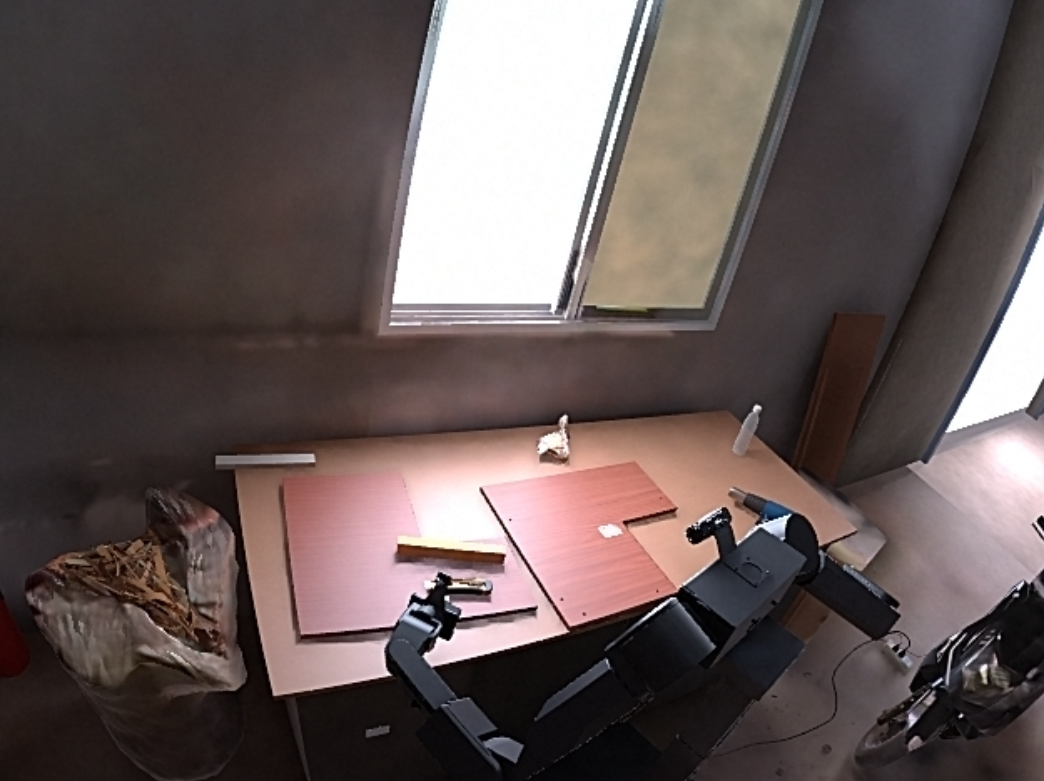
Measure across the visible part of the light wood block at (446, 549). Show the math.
Real size ≈ 26.0 cm
Edge pixels: (397, 545), (505, 555)
Size in pixels = √((505 - 397)² + (555 - 545)²) = 108 px
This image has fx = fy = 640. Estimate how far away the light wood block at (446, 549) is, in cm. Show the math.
Distance = focal length · real size / size in pixels = 640 · 26.0 / 108 = 154.1 cm
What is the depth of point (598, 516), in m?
1.742
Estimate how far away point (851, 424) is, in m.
3.040
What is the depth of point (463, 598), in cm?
136.5
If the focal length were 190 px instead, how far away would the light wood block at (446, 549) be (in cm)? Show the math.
Distance = focal length · real size / size in pixels = 190 · 26.0 / 108 = 45.7 cm
